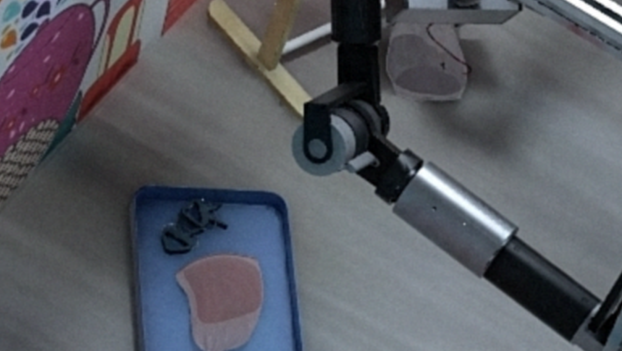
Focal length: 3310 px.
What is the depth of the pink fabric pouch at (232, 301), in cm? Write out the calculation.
Real size ≈ 8.8 cm
Opposite edges: (190, 309), (263, 296)
Size in pixels = √((263 − 190)² + (309 − 296)²) = 74 px
Depth = focal length × real size ÷ size in pixels = 3310 × 8.8 ÷ 74 = 393.6 cm
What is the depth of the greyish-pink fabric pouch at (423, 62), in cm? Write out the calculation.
Real size ≈ 10.2 cm
Opposite edges: (386, 62), (465, 62)
Size in pixels = 465 − 386 = 79 px
Depth = focal length × real size ÷ size in pixels = 3310 × 10.2 ÷ 79 = 427.4 cm
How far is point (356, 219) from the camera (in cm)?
401.8
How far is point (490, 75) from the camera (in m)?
4.220
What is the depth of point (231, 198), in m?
3.970
